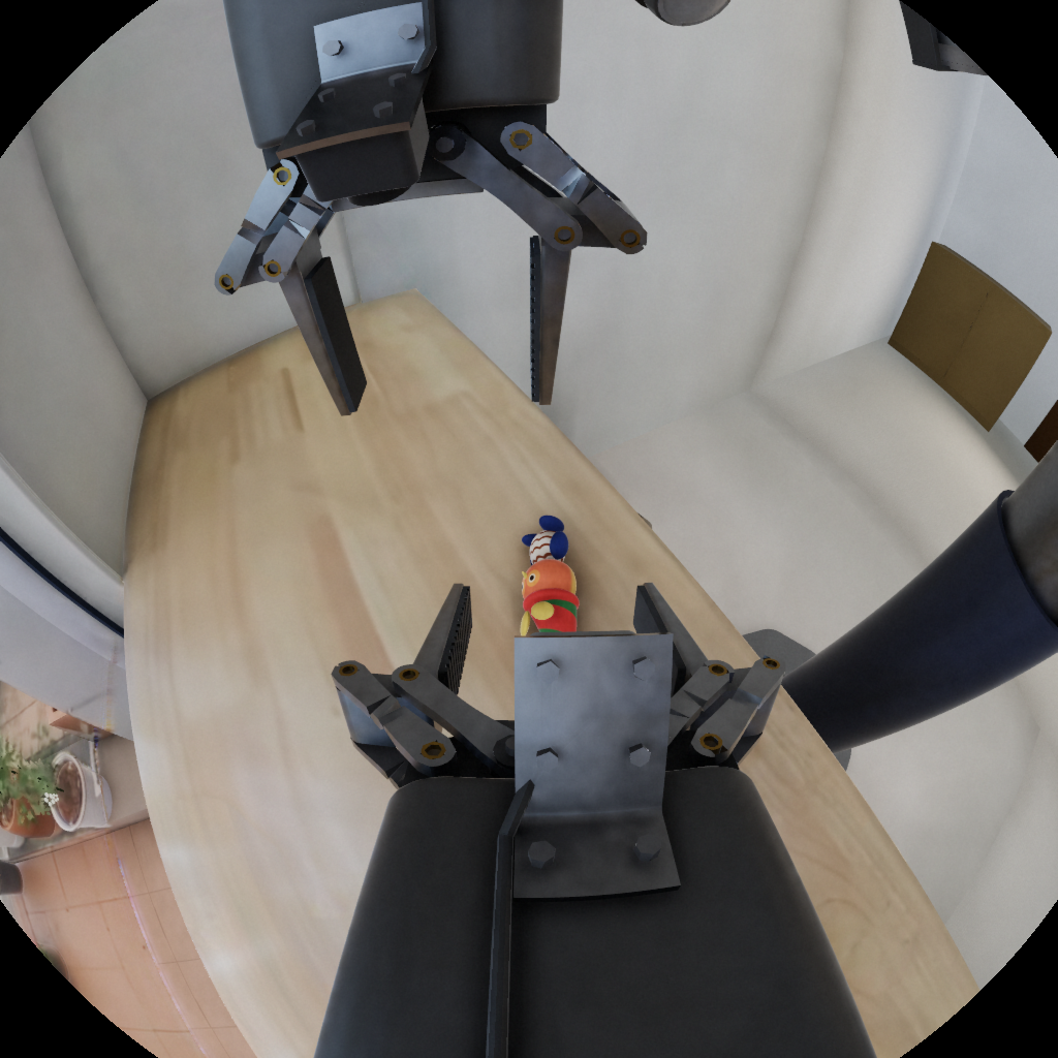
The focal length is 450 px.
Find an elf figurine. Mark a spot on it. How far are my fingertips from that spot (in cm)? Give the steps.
Where the fingertips would meet: pixel (552, 593), depth ≈ 20.6 cm
Elf figurine: pixel (556, 605), depth ≈ 23.4 cm
Forward = object depth - fingertip depth = 23.4 - 20.6 = 2.8 cm
Right of the fingertips ≈ 0.3 cm
Down from the fingertips ≈ 1.1 cm
Total distance = sqrt(forward^2 + right^2 + down^2) = sqrt(2.8^2 + 0.3^2 + 1.1^2) = 3.0 cm
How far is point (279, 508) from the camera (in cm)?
30.9
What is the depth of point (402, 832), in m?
0.069
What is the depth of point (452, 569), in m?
0.279
